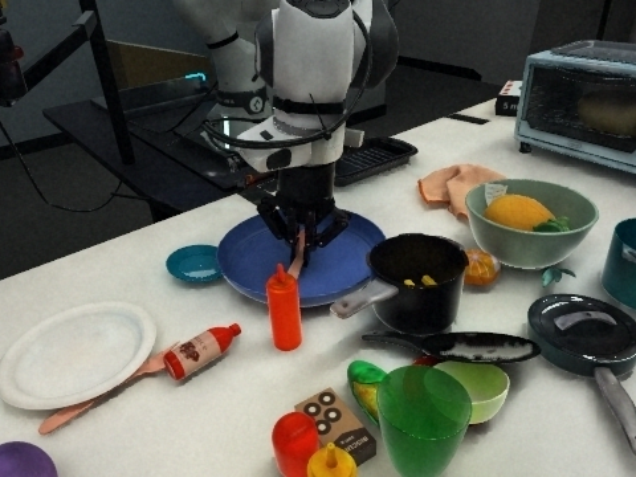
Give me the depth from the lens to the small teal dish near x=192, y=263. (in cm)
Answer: I'd estimate 71.0 cm.
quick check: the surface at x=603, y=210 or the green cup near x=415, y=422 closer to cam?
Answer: Looks like the green cup near x=415, y=422.
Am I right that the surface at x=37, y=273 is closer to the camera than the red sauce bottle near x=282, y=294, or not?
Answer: no
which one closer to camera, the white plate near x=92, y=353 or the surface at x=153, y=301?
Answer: The white plate near x=92, y=353, by the look of it.
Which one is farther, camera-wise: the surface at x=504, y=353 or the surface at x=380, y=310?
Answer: The surface at x=380, y=310 is further away.
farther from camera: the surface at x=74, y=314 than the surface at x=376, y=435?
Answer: yes
